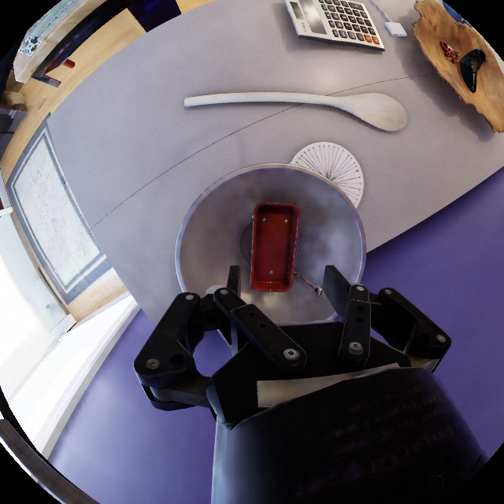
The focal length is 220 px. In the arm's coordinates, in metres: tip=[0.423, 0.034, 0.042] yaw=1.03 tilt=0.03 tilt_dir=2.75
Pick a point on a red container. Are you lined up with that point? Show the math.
Red container: at (268, 253)
Where the gripper would land: (270, 242)
Gap right in the image ≈ -0.002 m
Gap up in the image ≈ -0.014 m
Image right, in the arm's axes = (cos(yaw), sin(yaw)) = (cos(1.03), sin(1.03)) = (0.515, 0.857)
Image up, in the arm's axes = (-sin(yaw), cos(yaw)) = (-0.857, 0.515)
Move = gap right × image right + gap up × image up = -0.002 × (0.515, 0.857) + (-0.014) × (-0.857, 0.515) = (0.011, -0.009) m
Target = tip + move = (0.423, 0.034) + (0.011, -0.009) = (0.434, 0.025) m
Distance to move = √(0.011² + (-0.009)²) = 0.014 m
Lined up (within 0.02 m)? 0.014 < 0.02, so yes
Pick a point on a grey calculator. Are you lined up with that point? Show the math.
Grey calculator: at (328, 22)
Where the gripper would land: (270, 242)
Gap right in the image ≈ 0.080 m
Gap up in the image ≈ 0.310 m
Image right, in the arm's axes = (cos(yaw), sin(yaw)) = (cos(1.03), sin(1.03)) = (0.515, 0.857)
Image up, in the arm's axes = (-sin(yaw), cos(yaw)) = (-0.857, 0.515)
Move = gap right × image right + gap up × image up = 0.080 × (0.515, 0.857) + 0.310 × (-0.857, 0.515) = (-0.224, 0.228) m
Target = tip + move = (0.423, 0.034) + (-0.224, 0.228) = (0.199, 0.262) m
Distance to move = √((-0.224)² + 0.228²) = 0.320 m
Lined up (within 0.02 m)? 0.320 ≥ 0.02, so no
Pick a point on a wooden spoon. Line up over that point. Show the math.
Wooden spoon: at (385, 115)
Where the gripper would land: (270, 242)
Gap right in the image ≈ 0.160 m
Gap up in the image ≈ 0.178 m
Image right, in the arm's axes = (cos(yaw), sin(yaw)) = (cos(1.03), sin(1.03)) = (0.515, 0.857)
Image up, in the arm's axes = (-sin(yaw), cos(yaw)) = (-0.857, 0.515)
Move = gap right × image right + gap up × image up = 0.160 × (0.515, 0.857) + 0.178 × (-0.857, 0.515) = (-0.070, 0.229) m
Target = tip + move = (0.423, 0.034) + (-0.070, 0.229) = (0.353, 0.263) m
Distance to move = √((-0.070)² + 0.229²) = 0.239 m
Lined up to begin with (within 0.02 m)? 0.239 ≥ 0.02, so no
